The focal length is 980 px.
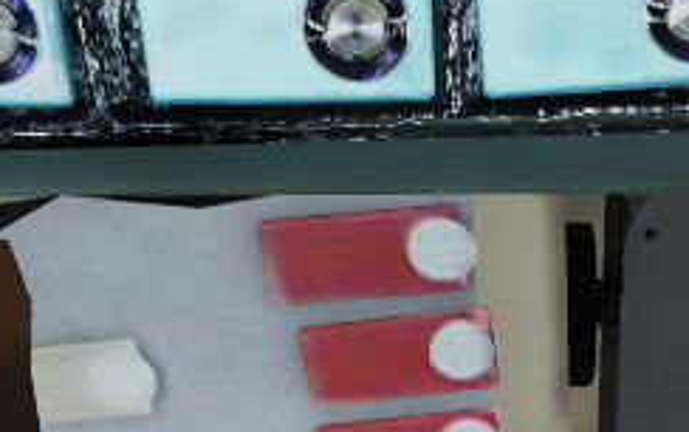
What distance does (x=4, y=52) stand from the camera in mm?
386

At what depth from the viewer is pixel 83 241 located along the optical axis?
25.83 inches

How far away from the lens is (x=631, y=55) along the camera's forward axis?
1.136 ft

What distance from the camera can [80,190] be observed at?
19.13 inches

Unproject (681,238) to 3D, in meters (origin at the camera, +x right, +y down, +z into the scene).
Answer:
(0.294, 0.018, 0.831)

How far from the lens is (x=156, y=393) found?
2.236 feet

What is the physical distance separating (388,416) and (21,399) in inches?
22.94

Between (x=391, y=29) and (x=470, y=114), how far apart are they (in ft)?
0.134

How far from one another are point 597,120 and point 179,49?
153 mm

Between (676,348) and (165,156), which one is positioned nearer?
(165,156)

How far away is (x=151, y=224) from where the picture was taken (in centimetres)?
64.5

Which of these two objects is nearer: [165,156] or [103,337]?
[165,156]

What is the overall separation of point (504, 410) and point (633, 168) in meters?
0.319

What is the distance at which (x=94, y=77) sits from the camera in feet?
1.245

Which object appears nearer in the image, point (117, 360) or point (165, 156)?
point (165, 156)

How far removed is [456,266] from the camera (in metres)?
0.609

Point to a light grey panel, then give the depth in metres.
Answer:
(105,278), 0.661 metres

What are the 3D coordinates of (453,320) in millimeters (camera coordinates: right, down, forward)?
(69, 66, 620)
